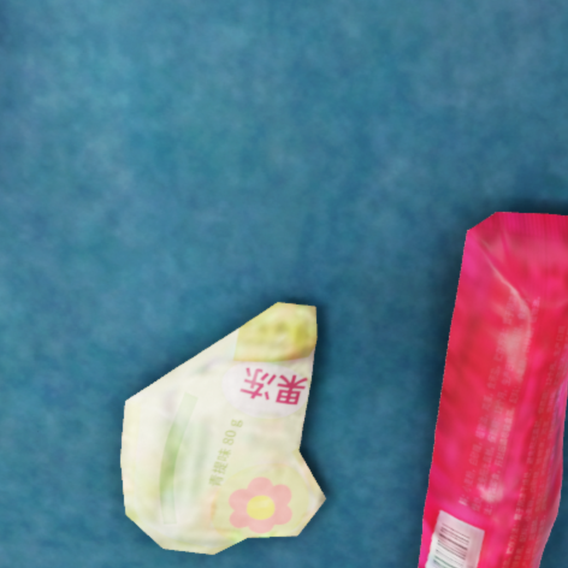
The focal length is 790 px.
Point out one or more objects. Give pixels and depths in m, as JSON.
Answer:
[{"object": "jelly pouch", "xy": [249, 404], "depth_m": 0.335}, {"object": "red long snack packet", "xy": [500, 441], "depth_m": 0.322}]

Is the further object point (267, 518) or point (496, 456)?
point (267, 518)

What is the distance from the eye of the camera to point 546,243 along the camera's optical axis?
31.4 cm

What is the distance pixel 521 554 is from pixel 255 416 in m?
0.12

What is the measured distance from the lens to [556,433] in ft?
1.09

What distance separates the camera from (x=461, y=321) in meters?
0.32

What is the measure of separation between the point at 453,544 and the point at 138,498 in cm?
13.3

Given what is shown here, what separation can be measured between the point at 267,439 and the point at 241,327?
0.163ft

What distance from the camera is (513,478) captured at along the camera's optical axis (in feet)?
1.07

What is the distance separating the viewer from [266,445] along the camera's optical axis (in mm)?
342

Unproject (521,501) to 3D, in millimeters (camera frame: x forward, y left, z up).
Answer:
(327, -94, -86)

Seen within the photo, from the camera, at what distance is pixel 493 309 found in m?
0.31

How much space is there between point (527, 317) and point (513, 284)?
0.01m

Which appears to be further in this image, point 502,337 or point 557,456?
point 557,456

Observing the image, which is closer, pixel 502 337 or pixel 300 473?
pixel 502 337

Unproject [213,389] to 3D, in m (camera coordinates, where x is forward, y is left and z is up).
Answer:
(0.333, 0.030, -0.044)

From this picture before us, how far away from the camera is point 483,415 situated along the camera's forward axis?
32.3 centimetres

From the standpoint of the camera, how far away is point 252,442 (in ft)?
1.11
